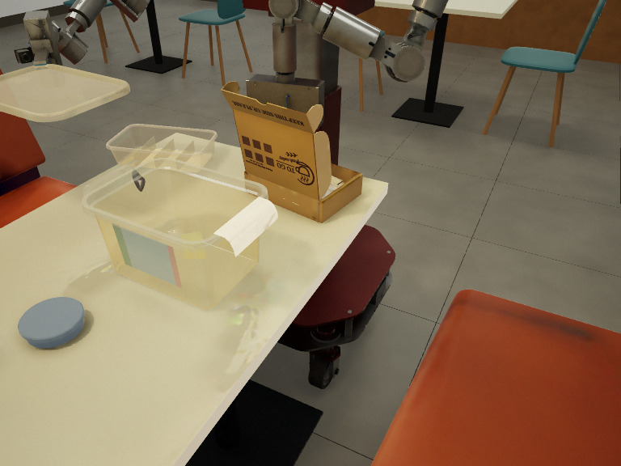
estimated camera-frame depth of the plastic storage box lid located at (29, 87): 92cm.
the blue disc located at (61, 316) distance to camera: 73cm.
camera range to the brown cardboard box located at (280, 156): 95cm.
